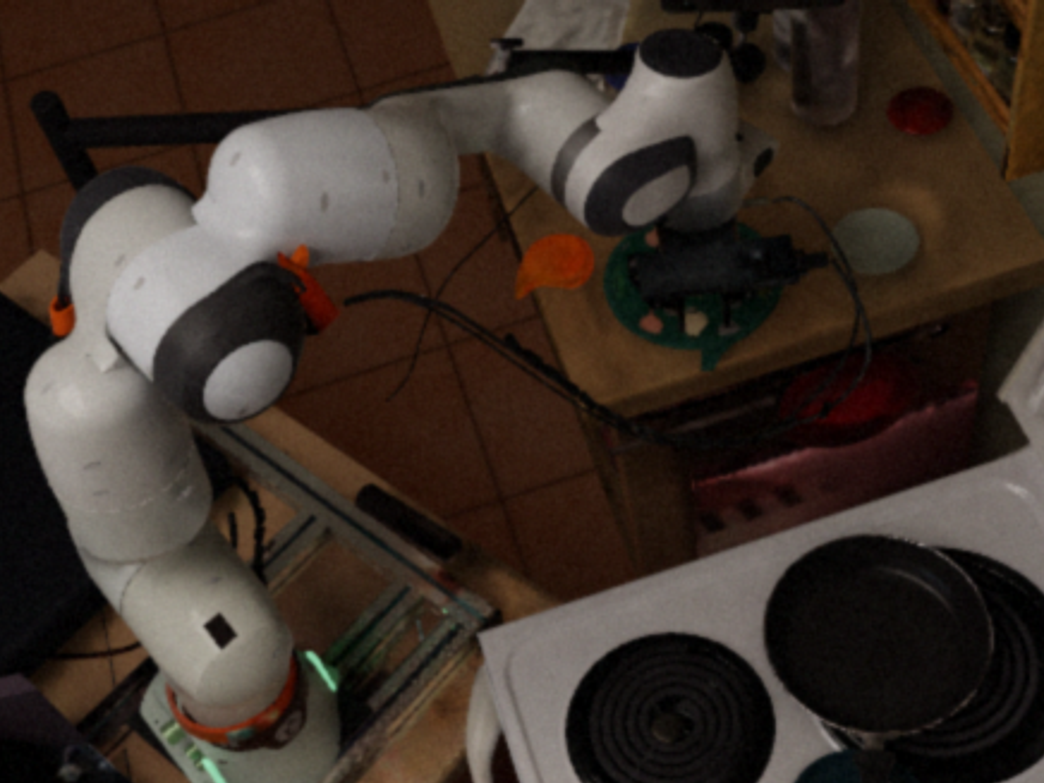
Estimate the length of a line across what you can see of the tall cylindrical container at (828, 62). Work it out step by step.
True size: about 7.6 cm
Edge pixels: (790, 62), (859, 62)
Size in pixels = 859 - 790 = 69 px
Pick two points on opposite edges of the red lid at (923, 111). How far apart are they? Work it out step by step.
True size: about 7.5 cm
Edge pixels: (886, 111), (953, 111)
Size in pixels = 953 - 886 = 67 px
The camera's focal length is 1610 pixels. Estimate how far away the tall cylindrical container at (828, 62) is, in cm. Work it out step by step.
Distance = focal length * true size / size in pixels = 1610 * 7.6 / 69 = 177.3 cm
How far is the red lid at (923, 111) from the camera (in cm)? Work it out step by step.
Distance = focal length * true size / size in pixels = 1610 * 7.5 / 67 = 180.2 cm
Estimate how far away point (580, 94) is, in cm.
133.9
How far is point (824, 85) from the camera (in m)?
1.806
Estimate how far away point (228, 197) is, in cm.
109.9
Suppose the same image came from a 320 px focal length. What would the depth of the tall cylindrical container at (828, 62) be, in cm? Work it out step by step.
Distance = focal length * true size / size in pixels = 320 * 7.6 / 69 = 35.2 cm
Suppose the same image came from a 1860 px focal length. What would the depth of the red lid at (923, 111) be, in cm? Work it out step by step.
Distance = focal length * true size / size in pixels = 1860 * 7.5 / 67 = 208.2 cm
